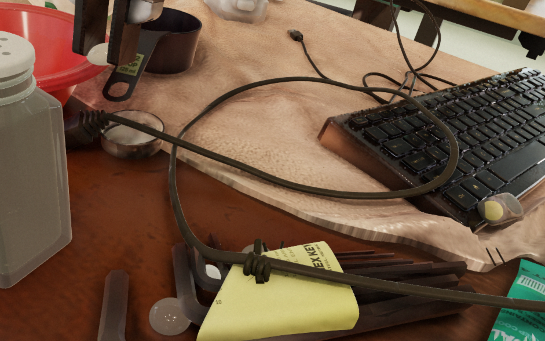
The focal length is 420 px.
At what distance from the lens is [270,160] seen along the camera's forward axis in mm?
314

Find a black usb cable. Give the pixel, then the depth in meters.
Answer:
[380,75], 0.498 meters

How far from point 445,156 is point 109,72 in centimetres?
29.1

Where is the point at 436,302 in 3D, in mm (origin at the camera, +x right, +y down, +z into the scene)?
(84, 68, 221)

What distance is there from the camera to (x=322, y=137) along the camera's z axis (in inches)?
13.69

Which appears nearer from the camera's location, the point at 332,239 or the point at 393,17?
the point at 332,239

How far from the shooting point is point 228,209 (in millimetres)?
270

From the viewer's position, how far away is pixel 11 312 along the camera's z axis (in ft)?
0.603

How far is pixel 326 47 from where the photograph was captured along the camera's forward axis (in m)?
0.565

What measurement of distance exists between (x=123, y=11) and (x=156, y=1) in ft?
0.057

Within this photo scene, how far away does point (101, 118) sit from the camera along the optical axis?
0.904 ft

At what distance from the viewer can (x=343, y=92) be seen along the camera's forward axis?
450mm

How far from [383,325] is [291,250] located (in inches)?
2.28

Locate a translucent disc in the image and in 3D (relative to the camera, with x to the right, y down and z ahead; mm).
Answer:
(161, 320), at (-49, 67, 189)

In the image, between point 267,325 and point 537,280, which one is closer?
point 267,325

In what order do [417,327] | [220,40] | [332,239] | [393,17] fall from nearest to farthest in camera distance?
1. [417,327]
2. [332,239]
3. [220,40]
4. [393,17]

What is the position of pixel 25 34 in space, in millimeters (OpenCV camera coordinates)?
(-200, -110, 339)

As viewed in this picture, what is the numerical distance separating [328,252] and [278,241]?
4.2cm

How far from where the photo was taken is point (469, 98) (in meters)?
0.450
